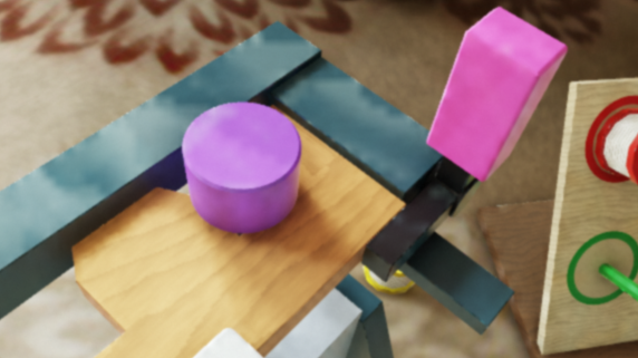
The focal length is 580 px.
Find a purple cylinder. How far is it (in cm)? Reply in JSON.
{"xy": [237, 154], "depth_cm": 11.6}
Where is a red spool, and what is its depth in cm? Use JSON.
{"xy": [619, 151], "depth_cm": 38.0}
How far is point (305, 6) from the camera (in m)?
0.687
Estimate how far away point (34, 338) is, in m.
0.434
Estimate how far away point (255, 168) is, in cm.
11.5
